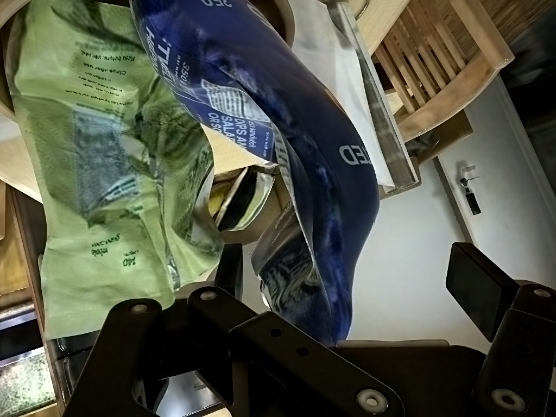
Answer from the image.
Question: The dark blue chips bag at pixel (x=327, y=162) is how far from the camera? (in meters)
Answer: 0.238 m.

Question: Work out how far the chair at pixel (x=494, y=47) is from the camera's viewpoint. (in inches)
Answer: Approximately 29.9 in.

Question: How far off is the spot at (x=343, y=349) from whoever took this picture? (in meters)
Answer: Around 0.098 m.

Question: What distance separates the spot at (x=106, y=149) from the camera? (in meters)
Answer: 0.379 m, roughly.

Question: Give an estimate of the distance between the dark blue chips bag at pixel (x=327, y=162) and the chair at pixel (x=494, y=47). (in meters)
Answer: Looks like 0.709 m.

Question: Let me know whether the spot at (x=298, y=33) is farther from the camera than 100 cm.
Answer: No

